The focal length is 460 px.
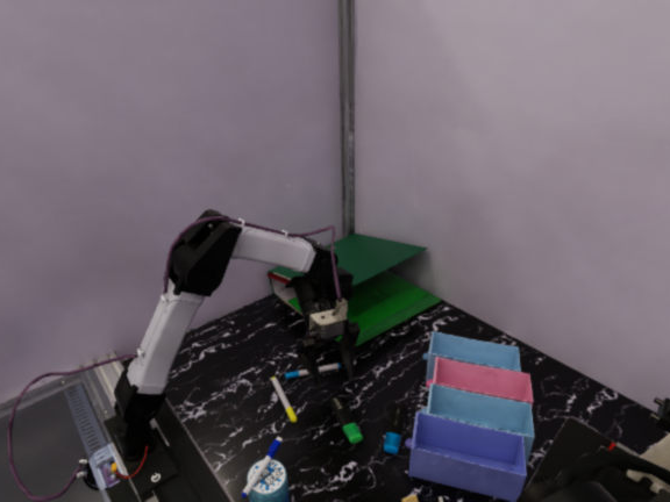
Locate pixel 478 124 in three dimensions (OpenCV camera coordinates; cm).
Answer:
(29.5, -26.3, 99.7)

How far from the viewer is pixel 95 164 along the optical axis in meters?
0.898

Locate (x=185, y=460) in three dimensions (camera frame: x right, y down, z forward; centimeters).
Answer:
(-27.3, 38.2, 82.4)

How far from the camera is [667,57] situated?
729 mm

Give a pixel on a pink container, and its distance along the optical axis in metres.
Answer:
(454,375), 0.947 metres

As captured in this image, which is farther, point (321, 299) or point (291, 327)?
point (291, 327)

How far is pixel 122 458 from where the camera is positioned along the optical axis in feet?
2.636

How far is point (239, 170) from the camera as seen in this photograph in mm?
1117

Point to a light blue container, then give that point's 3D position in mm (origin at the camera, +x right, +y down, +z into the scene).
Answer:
(484, 413), at (269, 295, 874)

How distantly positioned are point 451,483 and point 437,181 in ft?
2.134

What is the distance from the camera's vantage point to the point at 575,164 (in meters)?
0.880

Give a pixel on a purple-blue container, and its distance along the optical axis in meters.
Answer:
[477,457], 0.827 meters

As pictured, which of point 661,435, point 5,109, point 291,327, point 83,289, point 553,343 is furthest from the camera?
point 291,327

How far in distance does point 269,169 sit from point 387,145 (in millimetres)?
310

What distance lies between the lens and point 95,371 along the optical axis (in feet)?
3.299

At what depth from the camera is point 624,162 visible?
0.821m

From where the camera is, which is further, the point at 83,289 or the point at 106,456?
the point at 83,289

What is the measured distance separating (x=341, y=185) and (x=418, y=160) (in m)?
0.275

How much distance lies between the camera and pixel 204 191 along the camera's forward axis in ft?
3.532

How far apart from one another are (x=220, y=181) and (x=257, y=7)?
0.391 m
